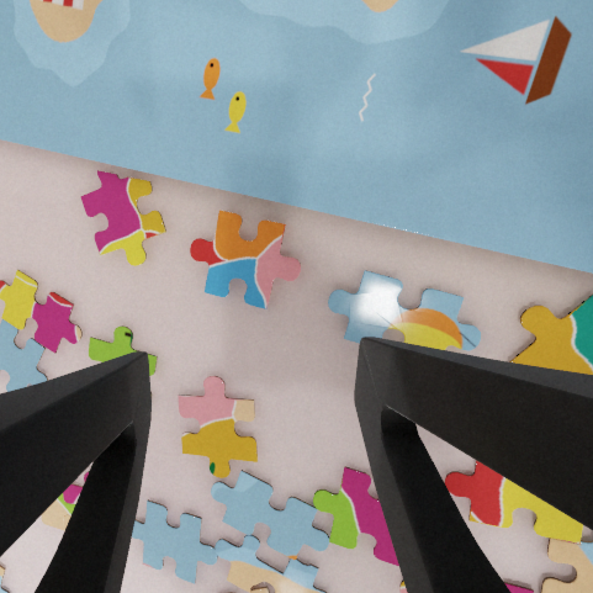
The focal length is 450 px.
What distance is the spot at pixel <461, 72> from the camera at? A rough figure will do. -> 0.12 m
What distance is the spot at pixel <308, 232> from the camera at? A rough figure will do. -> 0.14 m
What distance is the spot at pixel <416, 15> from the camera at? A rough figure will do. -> 0.12 m
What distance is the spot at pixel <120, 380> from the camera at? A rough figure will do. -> 0.06 m
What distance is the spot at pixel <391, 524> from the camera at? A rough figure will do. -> 0.07 m
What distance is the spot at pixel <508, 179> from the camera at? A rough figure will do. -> 0.12 m
